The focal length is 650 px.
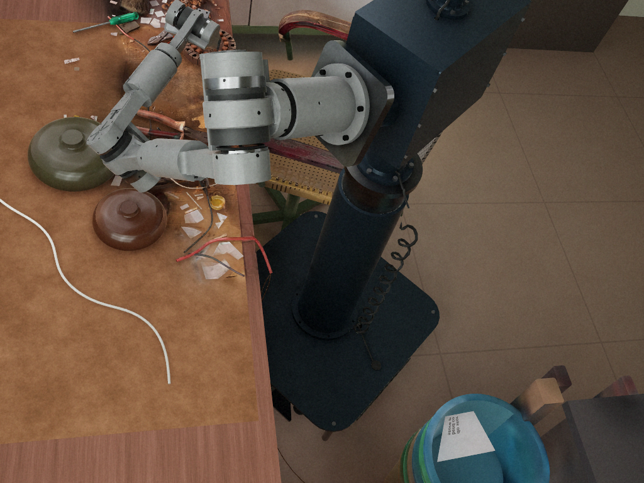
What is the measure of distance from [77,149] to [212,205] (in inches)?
11.25

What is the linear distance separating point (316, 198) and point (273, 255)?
24.3cm

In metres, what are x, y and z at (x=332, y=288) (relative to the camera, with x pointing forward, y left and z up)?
(1.591, -0.025, -0.116)

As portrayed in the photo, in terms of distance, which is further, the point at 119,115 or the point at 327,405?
the point at 327,405

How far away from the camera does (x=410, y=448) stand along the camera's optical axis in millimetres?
1535

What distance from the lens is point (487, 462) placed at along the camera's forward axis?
1.563 metres

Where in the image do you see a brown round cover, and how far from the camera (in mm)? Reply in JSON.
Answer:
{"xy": [136, 220], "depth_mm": 1235}

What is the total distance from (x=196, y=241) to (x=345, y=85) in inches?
19.58

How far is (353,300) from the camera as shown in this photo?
1653 millimetres

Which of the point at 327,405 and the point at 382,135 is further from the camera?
the point at 327,405

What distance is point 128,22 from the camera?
157.4 centimetres

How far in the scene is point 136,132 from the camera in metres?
1.122

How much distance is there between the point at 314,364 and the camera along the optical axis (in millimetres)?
1739

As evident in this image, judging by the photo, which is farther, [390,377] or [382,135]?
[390,377]

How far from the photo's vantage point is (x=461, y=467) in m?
1.544

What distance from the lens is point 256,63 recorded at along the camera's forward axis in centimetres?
80.3

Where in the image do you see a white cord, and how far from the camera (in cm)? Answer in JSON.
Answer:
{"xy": [77, 291], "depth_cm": 116.9}

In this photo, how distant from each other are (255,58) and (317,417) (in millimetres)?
1095

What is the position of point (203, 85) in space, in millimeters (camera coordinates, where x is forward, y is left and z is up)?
(858, 156, 206)
